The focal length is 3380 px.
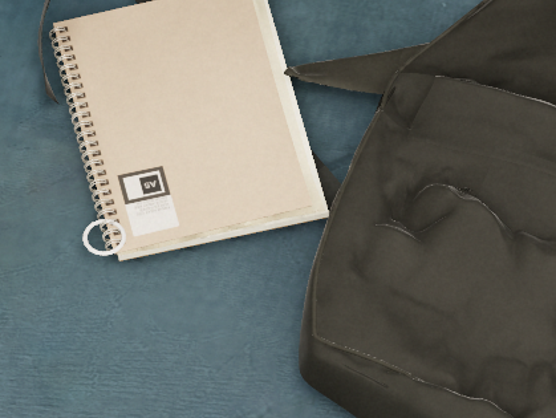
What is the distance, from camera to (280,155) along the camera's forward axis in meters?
2.381

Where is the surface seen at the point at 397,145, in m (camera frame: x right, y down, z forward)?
(0.084, -0.045, 2.379)

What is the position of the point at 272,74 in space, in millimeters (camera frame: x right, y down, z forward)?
(-4, -96, 2422)

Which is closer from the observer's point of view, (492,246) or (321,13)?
(492,246)

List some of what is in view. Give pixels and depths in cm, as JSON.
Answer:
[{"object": "tan spiral notebook", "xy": [235, 150], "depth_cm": 238.5}, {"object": "dark backpack", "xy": [502, 183], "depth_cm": 235.4}]

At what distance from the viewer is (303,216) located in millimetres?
2357

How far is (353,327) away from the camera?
7.469ft

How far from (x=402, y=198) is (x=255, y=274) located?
116mm

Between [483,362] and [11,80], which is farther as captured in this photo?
[11,80]

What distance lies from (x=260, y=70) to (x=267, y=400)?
266 millimetres

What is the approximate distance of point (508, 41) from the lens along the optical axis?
2.419 m

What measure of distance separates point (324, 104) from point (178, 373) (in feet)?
0.808

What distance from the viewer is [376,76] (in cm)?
242.9

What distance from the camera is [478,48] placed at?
242.1 centimetres

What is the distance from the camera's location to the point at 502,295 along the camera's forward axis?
2.297m

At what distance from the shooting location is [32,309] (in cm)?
232.7

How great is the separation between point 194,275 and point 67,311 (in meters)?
0.092
